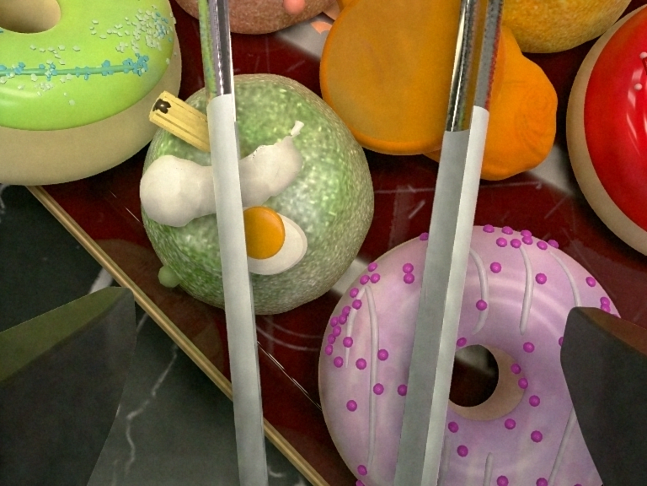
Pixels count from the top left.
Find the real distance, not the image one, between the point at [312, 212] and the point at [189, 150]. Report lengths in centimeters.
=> 2.8 cm
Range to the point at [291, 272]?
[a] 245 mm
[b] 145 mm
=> b
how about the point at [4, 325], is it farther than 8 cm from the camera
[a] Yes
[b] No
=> a
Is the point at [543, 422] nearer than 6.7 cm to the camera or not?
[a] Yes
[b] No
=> b
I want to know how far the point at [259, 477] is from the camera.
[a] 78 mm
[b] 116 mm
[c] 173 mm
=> b
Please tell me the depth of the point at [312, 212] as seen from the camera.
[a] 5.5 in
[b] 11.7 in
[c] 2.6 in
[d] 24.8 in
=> a
